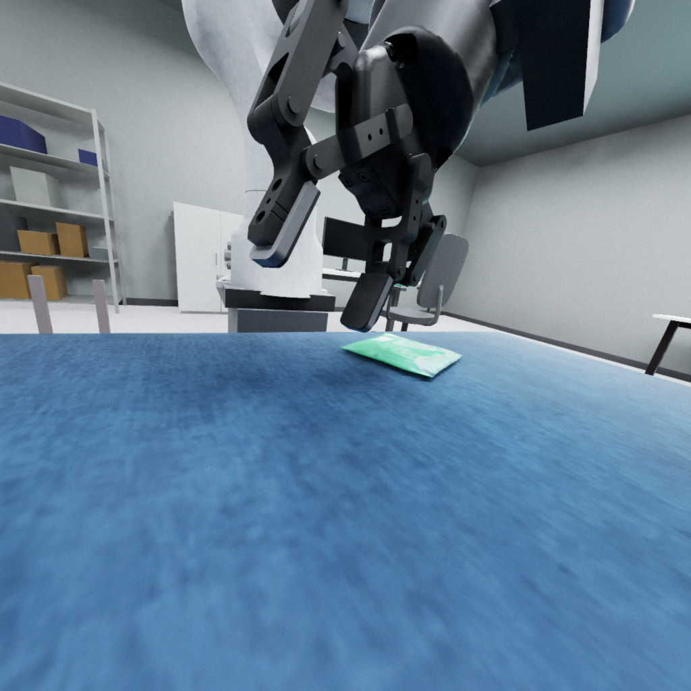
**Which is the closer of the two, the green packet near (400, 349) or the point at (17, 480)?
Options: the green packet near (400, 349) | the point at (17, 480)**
the point at (17, 480)

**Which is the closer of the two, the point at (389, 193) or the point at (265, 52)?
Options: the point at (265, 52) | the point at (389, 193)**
the point at (389, 193)

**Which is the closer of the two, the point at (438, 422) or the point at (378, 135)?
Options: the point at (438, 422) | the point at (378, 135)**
the point at (378, 135)

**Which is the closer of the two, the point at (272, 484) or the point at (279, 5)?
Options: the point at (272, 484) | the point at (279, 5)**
the point at (272, 484)

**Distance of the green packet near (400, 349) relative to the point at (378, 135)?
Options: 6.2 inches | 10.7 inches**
6.2 inches

